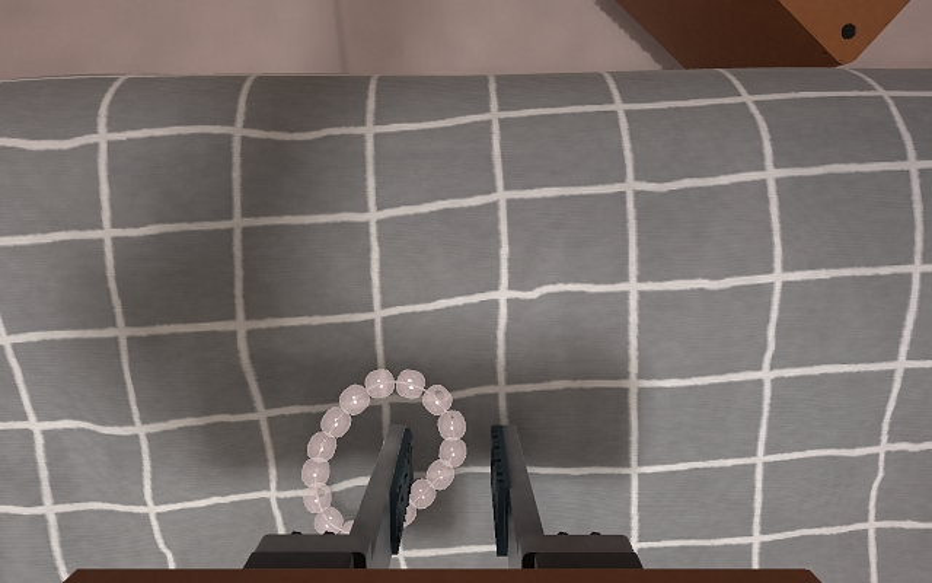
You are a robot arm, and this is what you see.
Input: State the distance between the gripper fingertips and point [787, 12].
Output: 17.6 in
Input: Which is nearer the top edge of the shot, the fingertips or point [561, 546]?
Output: the fingertips
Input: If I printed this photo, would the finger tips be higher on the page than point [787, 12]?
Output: no
